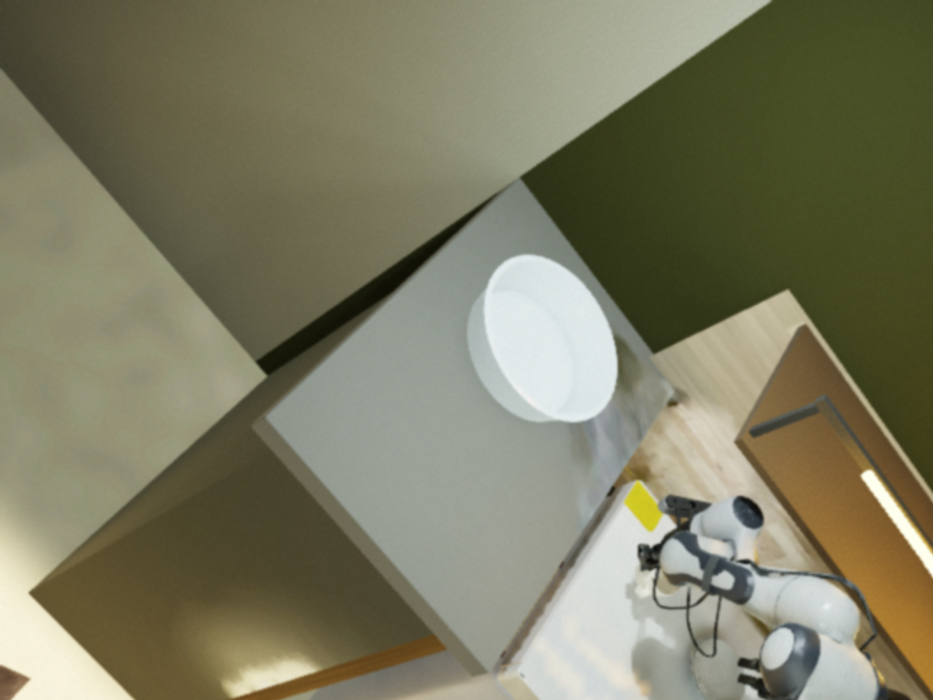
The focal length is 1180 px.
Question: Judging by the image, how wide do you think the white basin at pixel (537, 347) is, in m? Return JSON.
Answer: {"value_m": 0.32}

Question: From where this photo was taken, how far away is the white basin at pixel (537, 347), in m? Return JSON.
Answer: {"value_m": 2.25}

